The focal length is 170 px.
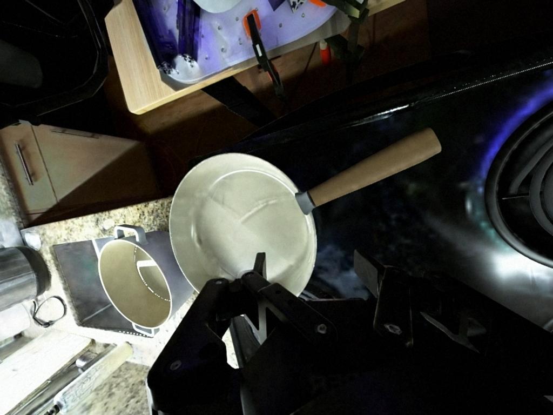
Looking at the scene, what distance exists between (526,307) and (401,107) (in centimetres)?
33.0

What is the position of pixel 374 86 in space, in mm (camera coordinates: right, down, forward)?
(176, -217, 311)

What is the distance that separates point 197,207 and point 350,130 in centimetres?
32.5

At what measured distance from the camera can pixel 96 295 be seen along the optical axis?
88.1cm

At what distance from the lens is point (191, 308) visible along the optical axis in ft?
0.267

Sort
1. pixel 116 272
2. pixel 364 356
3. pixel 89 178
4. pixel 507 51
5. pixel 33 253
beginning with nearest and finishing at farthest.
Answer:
pixel 364 356 < pixel 507 51 < pixel 116 272 < pixel 33 253 < pixel 89 178

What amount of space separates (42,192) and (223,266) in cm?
124.6

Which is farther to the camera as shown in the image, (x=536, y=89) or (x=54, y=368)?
(x=54, y=368)

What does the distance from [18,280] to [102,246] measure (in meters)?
0.258

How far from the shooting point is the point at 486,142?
0.741 ft

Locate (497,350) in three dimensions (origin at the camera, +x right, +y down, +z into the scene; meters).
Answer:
(0.077, 0.050, 0.060)

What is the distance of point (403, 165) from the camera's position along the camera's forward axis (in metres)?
0.200

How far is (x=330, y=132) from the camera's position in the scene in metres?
0.281

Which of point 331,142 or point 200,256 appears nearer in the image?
point 331,142

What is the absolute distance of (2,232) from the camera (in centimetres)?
85.9

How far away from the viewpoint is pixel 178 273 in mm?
420

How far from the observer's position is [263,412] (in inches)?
1.80
